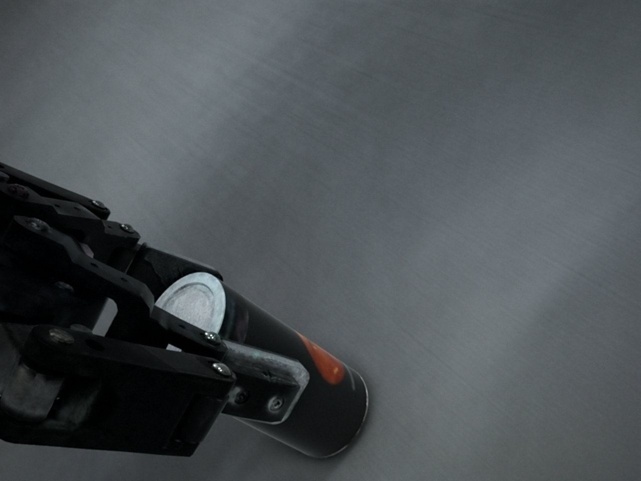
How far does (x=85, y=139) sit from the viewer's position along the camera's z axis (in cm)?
61.4

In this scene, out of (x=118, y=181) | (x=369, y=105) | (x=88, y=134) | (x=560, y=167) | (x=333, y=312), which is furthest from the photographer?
(x=88, y=134)

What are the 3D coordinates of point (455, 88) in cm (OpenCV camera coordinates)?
(6.7, -7.5, 37.8)

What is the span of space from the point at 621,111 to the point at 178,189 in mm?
280

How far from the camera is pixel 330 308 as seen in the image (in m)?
0.355

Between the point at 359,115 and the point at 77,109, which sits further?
the point at 77,109

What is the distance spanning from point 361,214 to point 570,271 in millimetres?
116

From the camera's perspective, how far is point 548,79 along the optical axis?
1.127 ft

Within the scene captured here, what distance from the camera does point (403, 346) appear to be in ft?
1.044

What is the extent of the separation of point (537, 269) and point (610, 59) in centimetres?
10.2

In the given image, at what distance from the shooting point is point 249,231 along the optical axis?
42.2 centimetres

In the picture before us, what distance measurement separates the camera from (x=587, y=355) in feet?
0.878

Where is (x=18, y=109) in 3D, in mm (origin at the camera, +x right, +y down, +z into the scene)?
(-295, -128, 745)

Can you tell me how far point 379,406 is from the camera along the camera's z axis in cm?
31.1

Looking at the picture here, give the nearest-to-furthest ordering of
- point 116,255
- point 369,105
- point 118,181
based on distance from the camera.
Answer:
point 116,255 < point 369,105 < point 118,181

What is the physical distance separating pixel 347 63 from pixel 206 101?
124 mm

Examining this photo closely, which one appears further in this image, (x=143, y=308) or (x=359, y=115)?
(x=359, y=115)

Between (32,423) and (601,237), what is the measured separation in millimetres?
211

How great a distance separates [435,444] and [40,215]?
163mm

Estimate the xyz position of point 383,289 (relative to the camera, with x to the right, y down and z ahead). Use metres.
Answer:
(0.028, 0.022, 0.341)

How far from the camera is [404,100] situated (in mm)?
397

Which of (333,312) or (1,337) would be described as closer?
(1,337)

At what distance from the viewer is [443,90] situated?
38.3 cm
